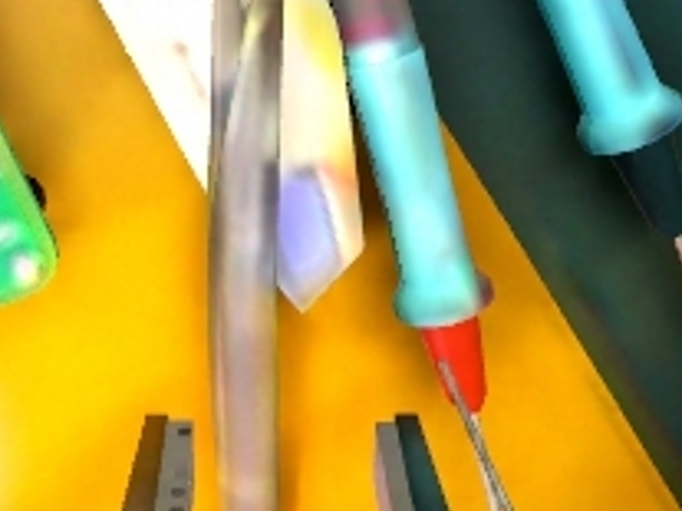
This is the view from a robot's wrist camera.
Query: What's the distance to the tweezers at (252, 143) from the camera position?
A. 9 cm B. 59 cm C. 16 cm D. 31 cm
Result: C.
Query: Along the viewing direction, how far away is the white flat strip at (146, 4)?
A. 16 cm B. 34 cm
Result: A.
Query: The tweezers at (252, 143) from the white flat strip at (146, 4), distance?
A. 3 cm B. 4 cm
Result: A.
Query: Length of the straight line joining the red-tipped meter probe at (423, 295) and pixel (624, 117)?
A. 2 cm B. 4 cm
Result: B.
